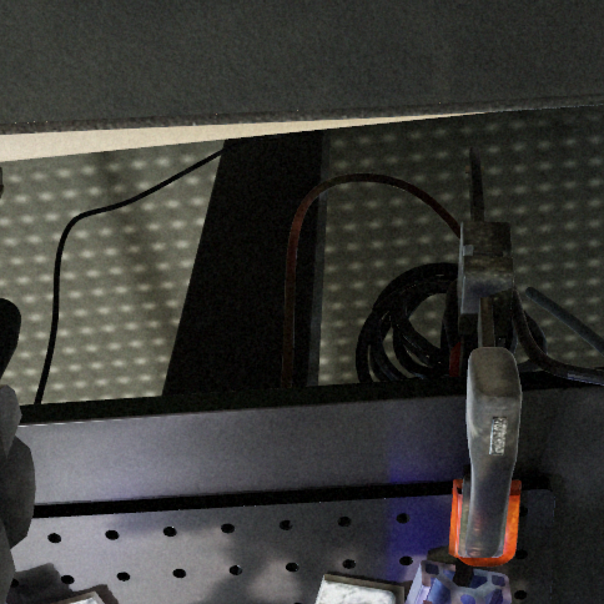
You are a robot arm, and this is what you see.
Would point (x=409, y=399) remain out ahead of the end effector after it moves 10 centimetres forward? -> yep
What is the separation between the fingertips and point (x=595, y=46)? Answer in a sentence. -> Point (x=595, y=46) lies roughly 25.4 centimetres from the fingertips.
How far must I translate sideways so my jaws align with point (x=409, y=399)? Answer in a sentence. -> Lining my fingers up with point (x=409, y=399) takes a sideways move of 1.6 centimetres to the right.
